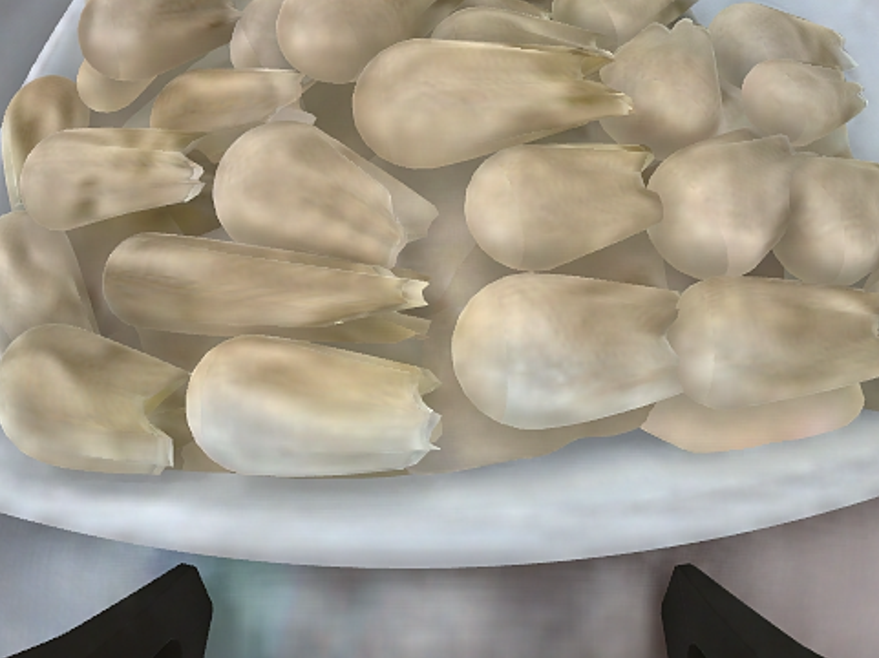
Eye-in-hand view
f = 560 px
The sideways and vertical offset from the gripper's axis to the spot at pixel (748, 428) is 6.0 centimeters to the right and 2.7 centimeters up.
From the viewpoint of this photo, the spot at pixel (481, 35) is 12.1 centimeters away.
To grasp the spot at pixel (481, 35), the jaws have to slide right.
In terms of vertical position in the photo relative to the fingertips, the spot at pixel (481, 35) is further up.
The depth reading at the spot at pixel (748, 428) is 9.3 centimeters.
